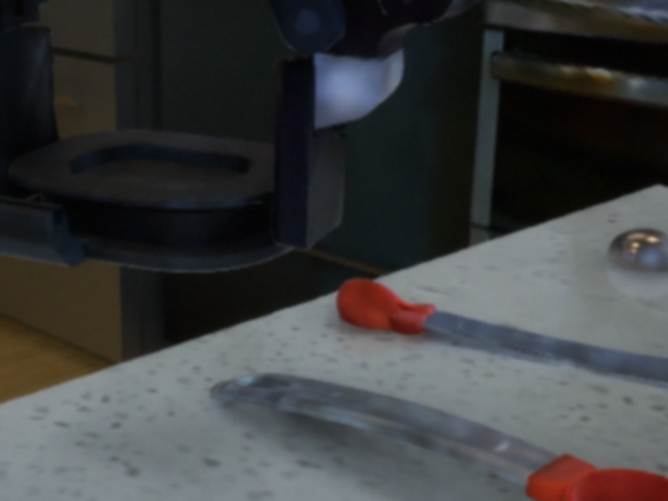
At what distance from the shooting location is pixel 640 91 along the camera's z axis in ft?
5.030

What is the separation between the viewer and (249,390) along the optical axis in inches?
10.34

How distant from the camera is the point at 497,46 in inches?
67.57

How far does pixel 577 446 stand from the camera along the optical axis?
0.838 feet

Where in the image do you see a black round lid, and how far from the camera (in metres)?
[204,214], 0.230 metres

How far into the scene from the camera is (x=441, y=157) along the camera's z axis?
189.9 centimetres

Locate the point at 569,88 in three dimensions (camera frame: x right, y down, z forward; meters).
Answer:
(0.308, -0.213, 1.601)

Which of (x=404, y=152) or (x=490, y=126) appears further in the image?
(x=404, y=152)

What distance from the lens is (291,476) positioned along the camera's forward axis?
0.778 feet

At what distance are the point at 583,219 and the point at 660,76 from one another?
1211 millimetres

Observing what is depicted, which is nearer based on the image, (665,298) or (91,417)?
(91,417)

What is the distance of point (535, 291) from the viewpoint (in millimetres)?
349

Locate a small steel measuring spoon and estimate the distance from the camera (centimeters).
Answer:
(623,253), 37.1 centimeters

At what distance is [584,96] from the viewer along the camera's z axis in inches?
64.75

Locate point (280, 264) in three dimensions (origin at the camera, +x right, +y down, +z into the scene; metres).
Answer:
(-0.099, 0.026, 2.182)

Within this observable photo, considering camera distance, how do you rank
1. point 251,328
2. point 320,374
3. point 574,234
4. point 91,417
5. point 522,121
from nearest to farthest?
point 91,417
point 320,374
point 251,328
point 574,234
point 522,121

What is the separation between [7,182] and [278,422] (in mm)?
78

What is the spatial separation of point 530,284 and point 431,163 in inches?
61.79

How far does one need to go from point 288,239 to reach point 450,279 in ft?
0.443
